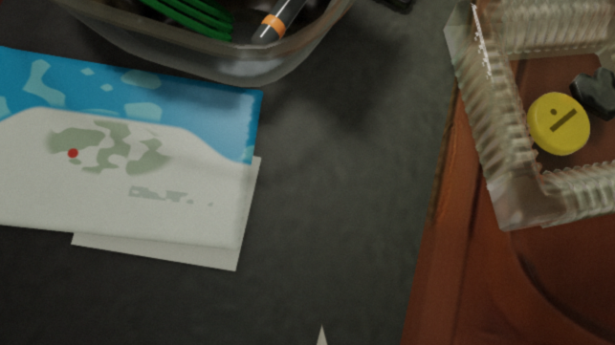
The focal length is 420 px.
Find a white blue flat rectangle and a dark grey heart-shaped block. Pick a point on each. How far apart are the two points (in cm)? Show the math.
White blue flat rectangle: at (41, 147), depth ≈ 24.7 cm
Dark grey heart-shaped block: at (590, 94), depth ≈ 31.2 cm
Offset in the image plane ≈ 36.6 cm
Depth offset = 31.2 − 24.7 = 6.5 cm
Distance = √(offset in the image plane² + depth offset²) = √(36.6² + 6.5²) = 37.2 cm
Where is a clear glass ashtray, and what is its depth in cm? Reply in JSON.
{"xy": [489, 36], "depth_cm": 28.7}
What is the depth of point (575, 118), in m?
0.301
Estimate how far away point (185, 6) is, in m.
0.230
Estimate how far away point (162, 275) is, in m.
0.246
